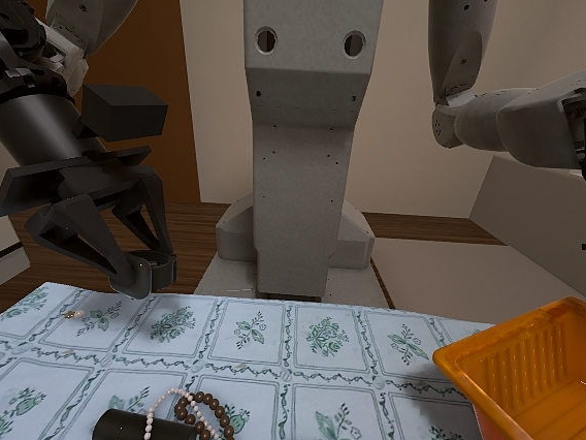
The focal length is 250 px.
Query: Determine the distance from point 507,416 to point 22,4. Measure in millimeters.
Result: 458
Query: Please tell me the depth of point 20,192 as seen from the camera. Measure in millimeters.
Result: 168
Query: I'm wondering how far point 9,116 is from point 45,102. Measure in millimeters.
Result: 23
